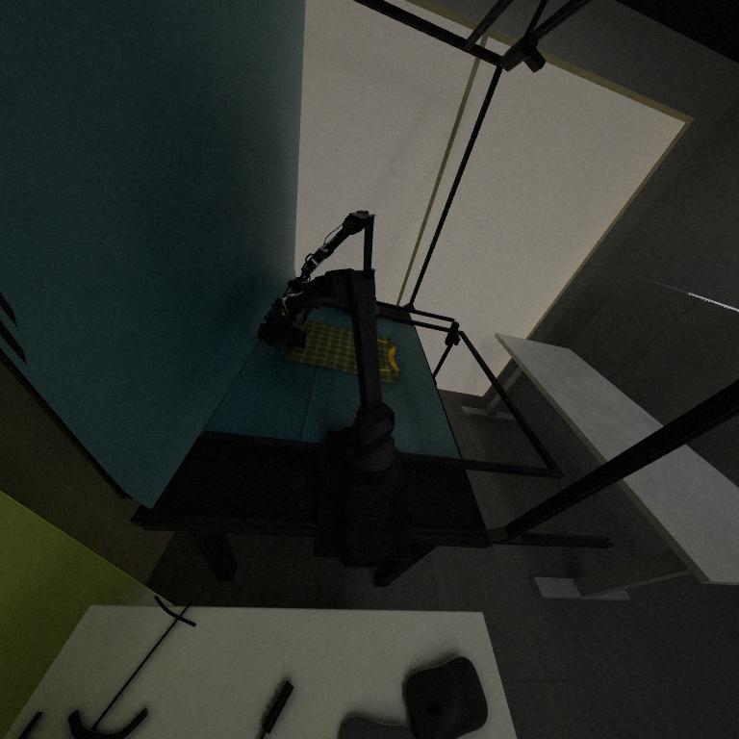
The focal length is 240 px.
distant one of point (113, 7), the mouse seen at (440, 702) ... the mouse seen at (440, 702)
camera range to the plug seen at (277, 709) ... 30.1 cm
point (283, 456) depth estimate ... 58.0 cm
